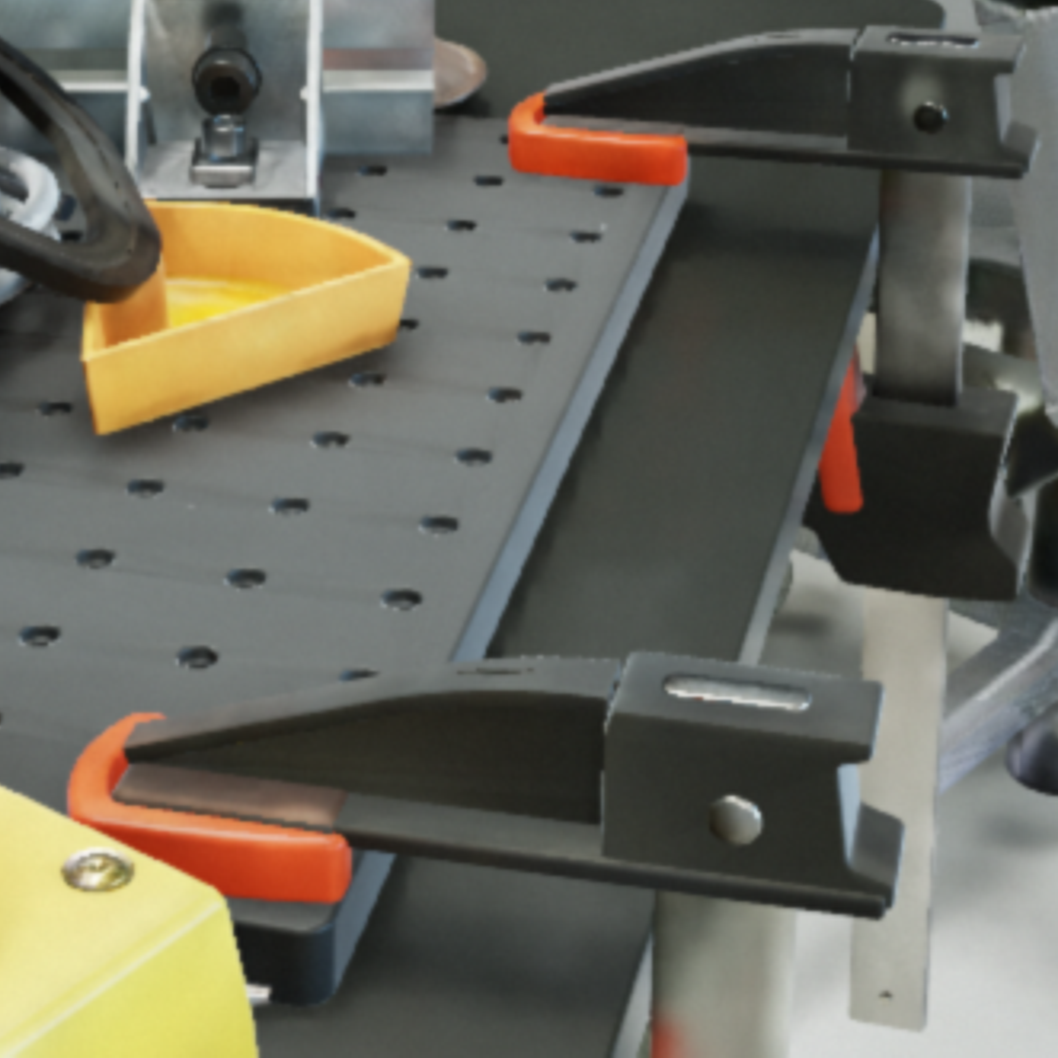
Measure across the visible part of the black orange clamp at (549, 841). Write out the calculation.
True size: about 10.9 cm
Opposite edges: (70, 781), (897, 885)
Size in pixels = sqrt((897 - 70)^2 + (885 - 781)^2) = 834 px
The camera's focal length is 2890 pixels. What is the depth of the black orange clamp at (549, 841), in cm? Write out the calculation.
Distance from the camera = focal length * true size / size in pixels = 2890 * 10.9 / 834 = 37.8 cm
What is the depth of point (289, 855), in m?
0.38
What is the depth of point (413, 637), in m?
0.44
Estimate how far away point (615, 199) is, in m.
0.60
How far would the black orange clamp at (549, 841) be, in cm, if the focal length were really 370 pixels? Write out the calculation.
Distance from the camera = focal length * true size / size in pixels = 370 * 10.9 / 834 = 4.8 cm
